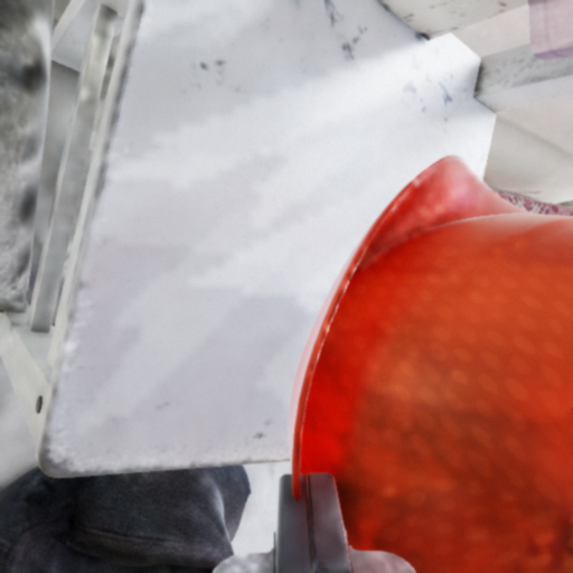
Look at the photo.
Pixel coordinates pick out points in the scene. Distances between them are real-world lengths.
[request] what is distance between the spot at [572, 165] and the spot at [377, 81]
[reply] 50.6 cm
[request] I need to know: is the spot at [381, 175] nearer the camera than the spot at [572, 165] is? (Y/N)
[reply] Y
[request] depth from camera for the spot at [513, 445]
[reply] 10.2 cm
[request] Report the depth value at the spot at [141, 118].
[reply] 19.2 cm
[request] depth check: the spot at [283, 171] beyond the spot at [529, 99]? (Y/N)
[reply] N
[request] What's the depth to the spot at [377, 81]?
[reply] 27.1 cm
